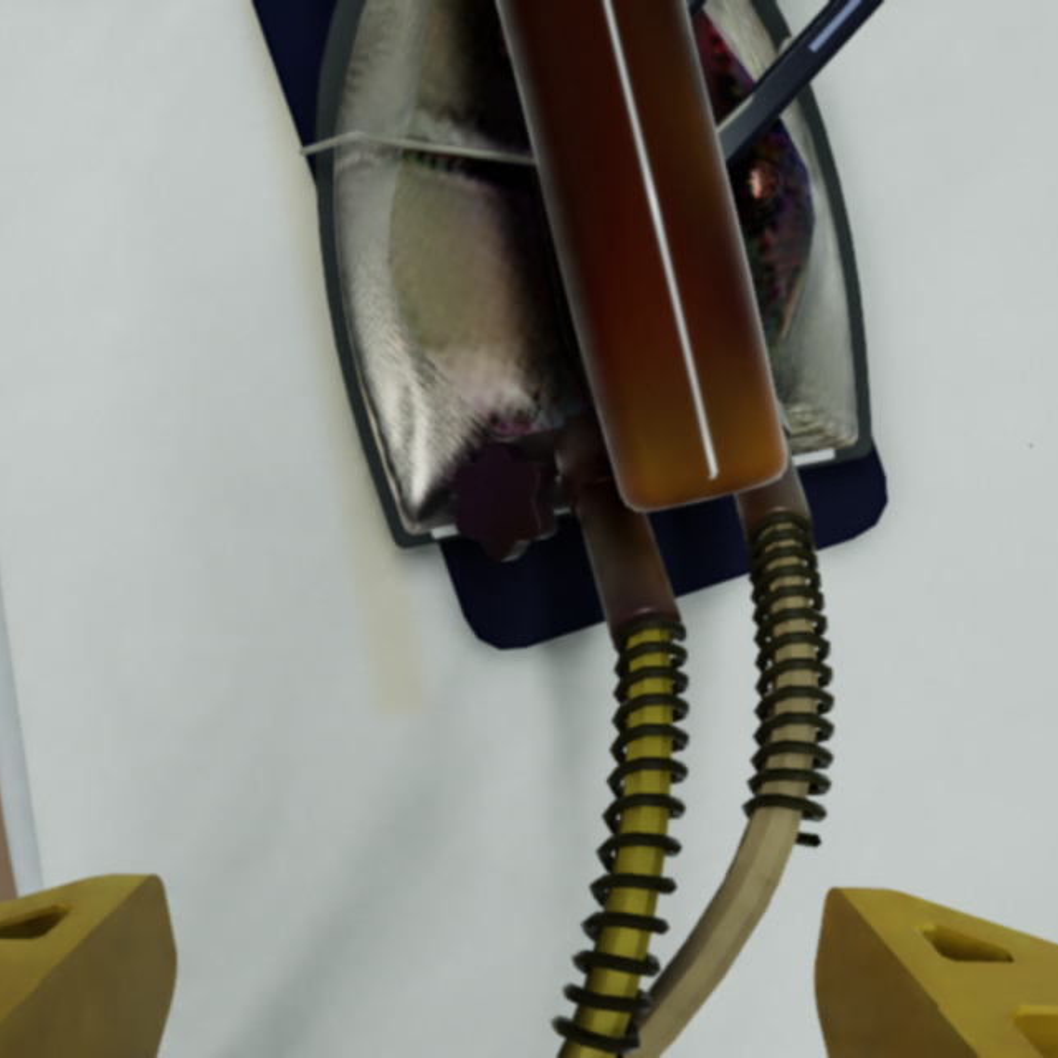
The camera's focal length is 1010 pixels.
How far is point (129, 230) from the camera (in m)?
0.279
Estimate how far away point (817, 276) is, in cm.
21.8
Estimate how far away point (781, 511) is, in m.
0.196
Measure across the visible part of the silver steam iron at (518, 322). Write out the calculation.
True size ≈ 13.5 cm
Opposite edges: (331, 322), (864, 322)
Size in pixels = 864 − 331 = 533 px
